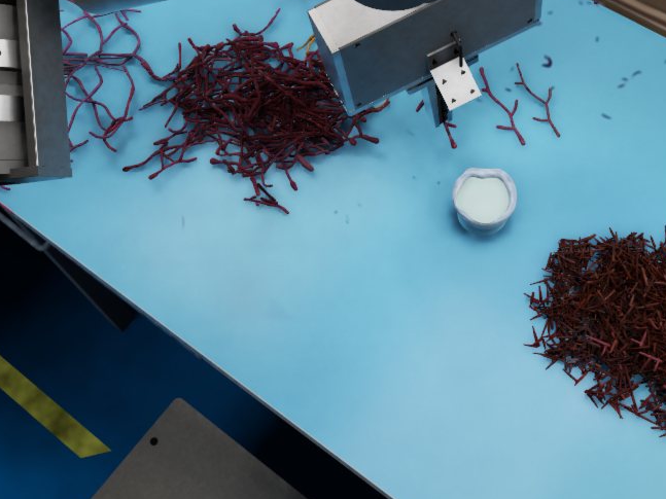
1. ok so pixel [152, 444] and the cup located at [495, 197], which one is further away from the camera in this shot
pixel [152, 444]
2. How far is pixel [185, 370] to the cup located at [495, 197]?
around 90.9 cm
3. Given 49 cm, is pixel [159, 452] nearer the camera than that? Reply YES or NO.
NO
